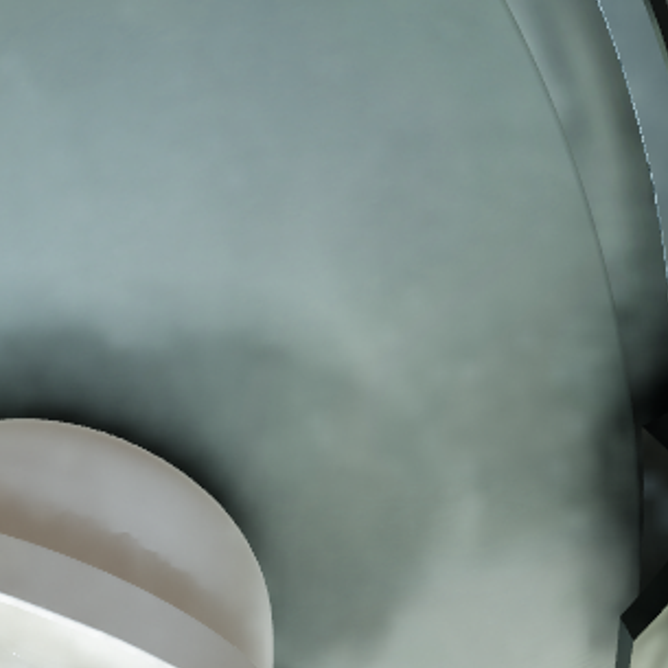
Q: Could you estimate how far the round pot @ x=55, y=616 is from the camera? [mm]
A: 51 millimeters.
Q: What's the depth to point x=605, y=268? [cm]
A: 11.1 centimeters.
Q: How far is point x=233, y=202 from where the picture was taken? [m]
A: 0.096 meters.
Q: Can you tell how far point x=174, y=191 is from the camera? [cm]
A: 9.4 centimeters.
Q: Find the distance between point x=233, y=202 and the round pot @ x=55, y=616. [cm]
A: 7.6 centimeters.
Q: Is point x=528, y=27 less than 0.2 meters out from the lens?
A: Yes.
